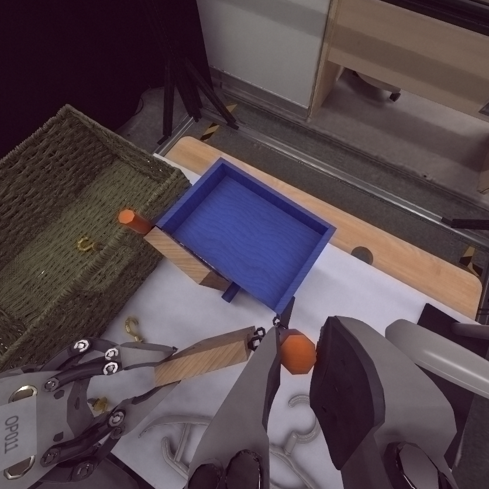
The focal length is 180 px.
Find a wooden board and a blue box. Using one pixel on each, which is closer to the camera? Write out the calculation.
Wooden board: at (168, 250), depth ≈ 20.0 cm
Blue box: at (227, 233), depth ≈ 23.0 cm
Comparison: 20.0 < 23.0
Closer: wooden board
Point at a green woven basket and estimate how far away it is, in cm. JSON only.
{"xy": [39, 340], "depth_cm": 24.6}
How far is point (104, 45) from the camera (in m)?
1.038
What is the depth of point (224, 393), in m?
0.319
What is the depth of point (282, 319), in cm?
18.4
